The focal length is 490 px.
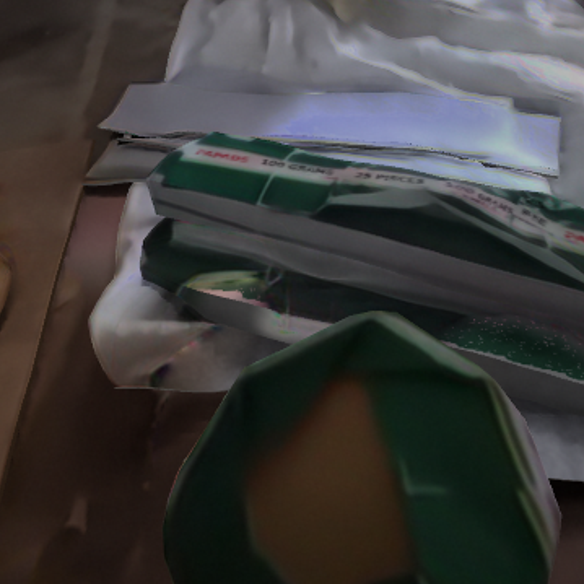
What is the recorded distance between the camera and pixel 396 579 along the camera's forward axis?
0.361 ft

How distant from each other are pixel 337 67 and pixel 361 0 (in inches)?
4.96

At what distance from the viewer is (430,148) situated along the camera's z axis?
1.315 feet

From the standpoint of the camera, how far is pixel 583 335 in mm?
251

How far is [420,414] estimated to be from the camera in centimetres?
13.2

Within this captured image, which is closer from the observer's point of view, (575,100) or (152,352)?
(152,352)

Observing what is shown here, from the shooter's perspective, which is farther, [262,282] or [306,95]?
[306,95]

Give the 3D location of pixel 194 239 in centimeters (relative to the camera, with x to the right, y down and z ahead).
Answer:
(-6.0, -3.3, 31.9)

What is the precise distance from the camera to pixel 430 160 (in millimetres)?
391

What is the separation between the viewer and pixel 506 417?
12.8cm

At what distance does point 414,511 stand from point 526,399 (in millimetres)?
178

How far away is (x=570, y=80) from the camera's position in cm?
44.5

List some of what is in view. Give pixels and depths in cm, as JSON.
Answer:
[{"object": "round green packet", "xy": [430, 514], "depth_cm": 11.7}]

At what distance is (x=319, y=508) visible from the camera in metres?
0.12

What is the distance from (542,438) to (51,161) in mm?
423

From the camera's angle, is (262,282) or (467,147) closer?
(262,282)

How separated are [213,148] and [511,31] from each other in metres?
0.38

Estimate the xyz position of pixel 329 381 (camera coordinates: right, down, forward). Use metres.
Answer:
(0.011, 0.026, 0.141)
